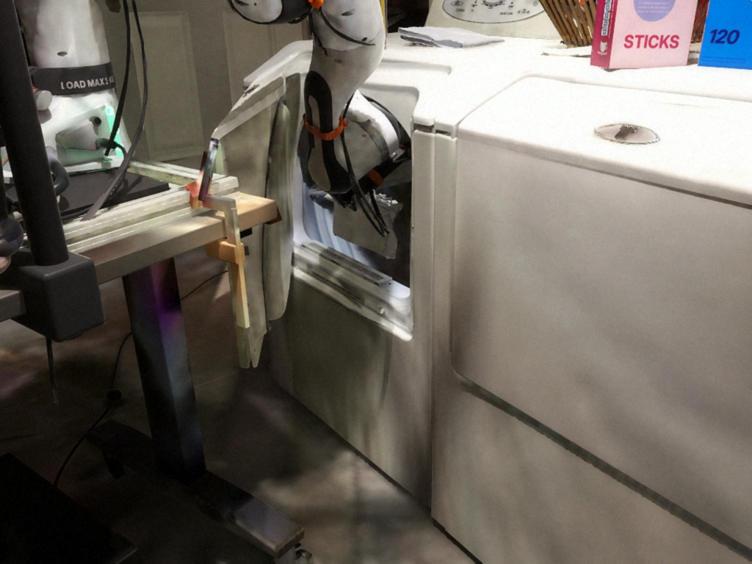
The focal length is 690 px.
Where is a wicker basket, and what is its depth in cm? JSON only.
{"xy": [569, 30], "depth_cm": 125.6}
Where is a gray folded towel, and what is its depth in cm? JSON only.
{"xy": [451, 38], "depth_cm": 141.5}
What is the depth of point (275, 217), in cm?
103.2
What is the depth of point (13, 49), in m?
0.64
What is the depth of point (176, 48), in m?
2.63
